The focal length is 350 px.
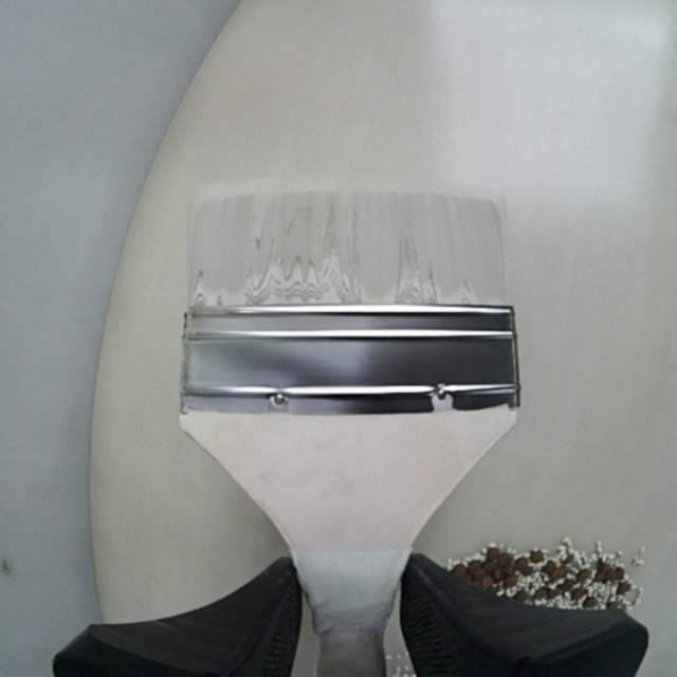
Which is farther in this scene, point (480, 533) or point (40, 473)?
point (40, 473)

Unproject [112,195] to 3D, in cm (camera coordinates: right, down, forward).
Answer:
(-20.7, -13.1, 25.3)

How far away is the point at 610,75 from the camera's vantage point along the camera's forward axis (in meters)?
0.13

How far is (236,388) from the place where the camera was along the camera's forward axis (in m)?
0.08

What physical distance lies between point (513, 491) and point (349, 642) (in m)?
0.12

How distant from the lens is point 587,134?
14.4 centimetres

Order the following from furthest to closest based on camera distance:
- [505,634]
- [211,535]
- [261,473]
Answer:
[211,535]
[261,473]
[505,634]

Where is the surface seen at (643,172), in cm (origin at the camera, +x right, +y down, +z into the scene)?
(17.7, -9.6, 13.0)

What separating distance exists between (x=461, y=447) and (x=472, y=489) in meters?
0.10

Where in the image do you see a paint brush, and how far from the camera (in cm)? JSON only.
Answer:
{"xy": [302, 324], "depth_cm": 8.7}

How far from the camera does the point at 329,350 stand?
0.281 feet

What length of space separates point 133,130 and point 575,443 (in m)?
0.41

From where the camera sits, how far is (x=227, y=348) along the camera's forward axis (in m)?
0.09

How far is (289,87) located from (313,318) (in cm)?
24.2

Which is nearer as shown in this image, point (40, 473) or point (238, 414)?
point (238, 414)

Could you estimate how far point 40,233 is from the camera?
200mm

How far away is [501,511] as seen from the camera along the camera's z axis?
152 mm

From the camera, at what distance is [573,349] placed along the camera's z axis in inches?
5.75
